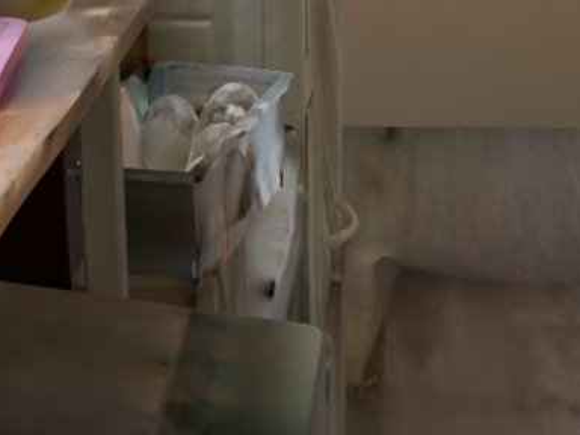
1. For the log: distance between the spot at pixel (330, 346) and the spot at pixel (343, 426), in feet? Roughly is fine.
They're about 1 ft apart.
2. Distance of the spot at pixel (136, 71) from the lens, in feet? Roughly is fine.
Somewhere near 5 ft.
3. closer one? the spot at pixel (343, 426) / the spot at pixel (9, 354)
The spot at pixel (9, 354), by the look of it.
4. Can you estimate how far the spot at pixel (111, 275) is from the spot at pixel (136, 71), in feet? Roughly is fine.
They're about 1 ft apart.
5. how far away is the spot at pixel (307, 275) from the camera in this shot
[feet] Roughly is fine.
Around 5 ft.
